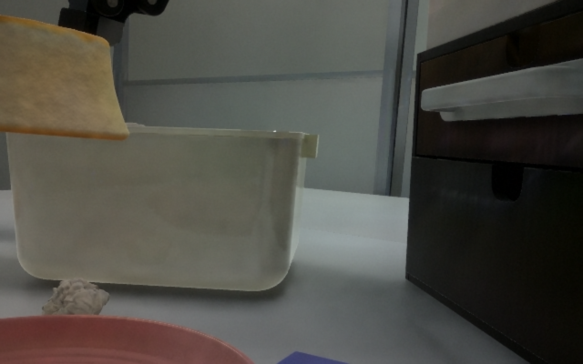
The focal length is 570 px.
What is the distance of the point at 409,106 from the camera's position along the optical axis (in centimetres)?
138.5

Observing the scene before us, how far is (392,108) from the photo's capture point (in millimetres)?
1392

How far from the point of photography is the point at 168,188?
43.5 centimetres

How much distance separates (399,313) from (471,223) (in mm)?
87

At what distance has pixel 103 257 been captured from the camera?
0.45 metres

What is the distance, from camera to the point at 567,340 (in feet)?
0.97

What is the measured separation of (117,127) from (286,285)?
0.32 m

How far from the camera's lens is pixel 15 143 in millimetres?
442

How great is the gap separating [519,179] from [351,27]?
1.01m

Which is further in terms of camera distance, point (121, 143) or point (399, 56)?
point (399, 56)

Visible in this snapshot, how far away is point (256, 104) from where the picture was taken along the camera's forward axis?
5.351 feet

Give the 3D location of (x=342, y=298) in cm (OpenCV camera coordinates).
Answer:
(4.2, 9.5, 45.9)

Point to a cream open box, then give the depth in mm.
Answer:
(158, 226), 439 mm

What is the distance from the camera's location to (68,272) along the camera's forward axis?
0.45m

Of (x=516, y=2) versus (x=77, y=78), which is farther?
(x=516, y=2)

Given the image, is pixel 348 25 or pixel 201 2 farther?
pixel 201 2

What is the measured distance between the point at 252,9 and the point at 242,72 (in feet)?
0.59

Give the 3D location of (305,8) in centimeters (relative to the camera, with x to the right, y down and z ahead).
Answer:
(3.8, -46.8, 152.5)
